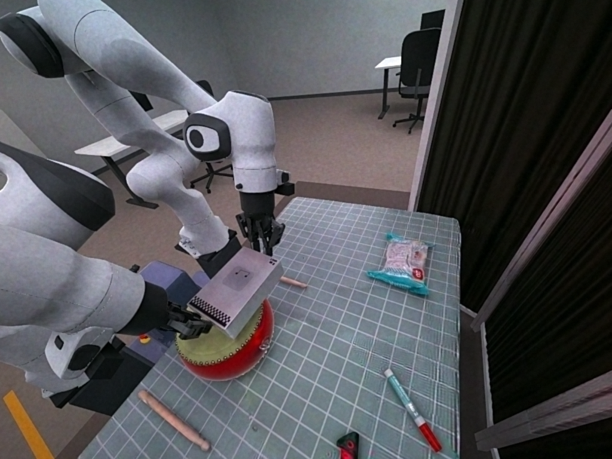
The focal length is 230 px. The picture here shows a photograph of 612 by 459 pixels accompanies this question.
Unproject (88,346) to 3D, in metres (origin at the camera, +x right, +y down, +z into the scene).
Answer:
(-0.256, 0.139, 0.270)

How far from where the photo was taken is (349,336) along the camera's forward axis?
0.58m

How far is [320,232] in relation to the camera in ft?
2.93

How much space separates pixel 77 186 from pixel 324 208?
2.666 feet

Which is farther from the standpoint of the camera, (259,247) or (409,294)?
(409,294)

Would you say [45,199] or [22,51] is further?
[22,51]

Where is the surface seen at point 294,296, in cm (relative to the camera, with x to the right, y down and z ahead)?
(-3.6, 20.3, 69.8)

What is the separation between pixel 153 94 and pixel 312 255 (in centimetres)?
61.0

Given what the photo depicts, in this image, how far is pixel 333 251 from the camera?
809 mm

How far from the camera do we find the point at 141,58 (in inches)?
16.89

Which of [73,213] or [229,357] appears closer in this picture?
[73,213]

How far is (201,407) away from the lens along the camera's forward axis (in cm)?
52.1

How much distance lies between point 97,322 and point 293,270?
547 mm

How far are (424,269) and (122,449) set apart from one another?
0.83 metres

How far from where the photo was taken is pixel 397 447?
423 mm

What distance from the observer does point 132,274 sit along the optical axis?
313 mm

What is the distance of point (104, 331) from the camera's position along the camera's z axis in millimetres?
277
